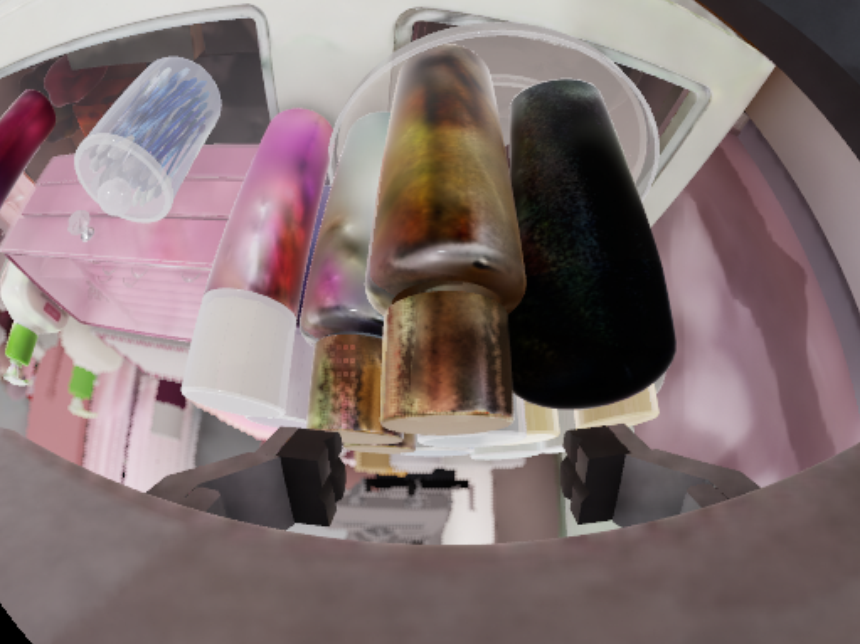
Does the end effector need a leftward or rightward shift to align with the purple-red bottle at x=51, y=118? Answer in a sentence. With respect to the fingers, the purple-red bottle at x=51, y=118 is located on the left.
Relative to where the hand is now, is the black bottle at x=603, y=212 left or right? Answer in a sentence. The lateral correction needed for the black bottle at x=603, y=212 is to the right.
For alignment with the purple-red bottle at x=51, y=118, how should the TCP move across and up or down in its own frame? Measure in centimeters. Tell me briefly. Go 31.6 centimeters left and 16.5 centimeters up.
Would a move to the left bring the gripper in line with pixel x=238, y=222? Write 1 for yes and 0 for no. 1
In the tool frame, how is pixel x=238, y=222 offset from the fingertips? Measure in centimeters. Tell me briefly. Shift 10.4 centimeters left, 6.5 centimeters up and 8.4 centimeters forward.
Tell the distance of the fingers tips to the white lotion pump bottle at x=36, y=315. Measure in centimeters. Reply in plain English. Straight-line range from the fingertips to the white lotion pump bottle at x=36, y=315: 39.8 centimeters.
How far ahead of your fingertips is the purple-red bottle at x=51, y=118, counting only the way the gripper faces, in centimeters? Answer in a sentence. The fingertips would come level with the purple-red bottle at x=51, y=118 after a forward move of 8.9 centimeters.
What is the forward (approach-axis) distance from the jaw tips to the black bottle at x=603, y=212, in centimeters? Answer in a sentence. Ignoring sideways offset, the black bottle at x=603, y=212 is ahead of the fingertips along the approach axis by 6.8 centimeters.
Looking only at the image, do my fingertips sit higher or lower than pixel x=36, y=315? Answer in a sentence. In the image, the fingertips appear lower than pixel x=36, y=315.
